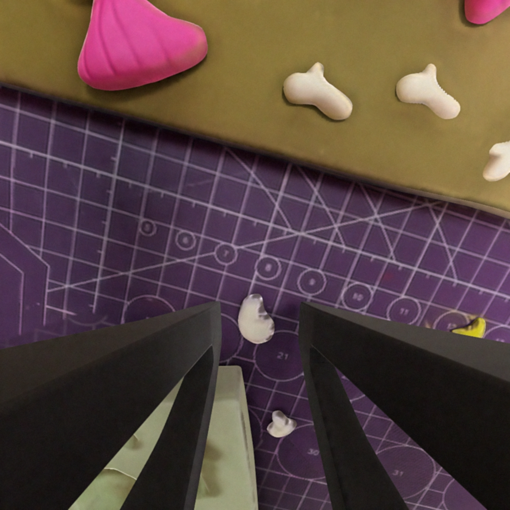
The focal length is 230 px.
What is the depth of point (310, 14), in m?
0.05
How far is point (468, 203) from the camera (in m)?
0.07
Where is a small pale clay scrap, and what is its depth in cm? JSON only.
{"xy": [251, 310], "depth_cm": 7.7}
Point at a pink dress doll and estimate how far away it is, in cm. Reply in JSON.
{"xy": [173, 45], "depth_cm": 5.1}
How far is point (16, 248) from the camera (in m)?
0.08
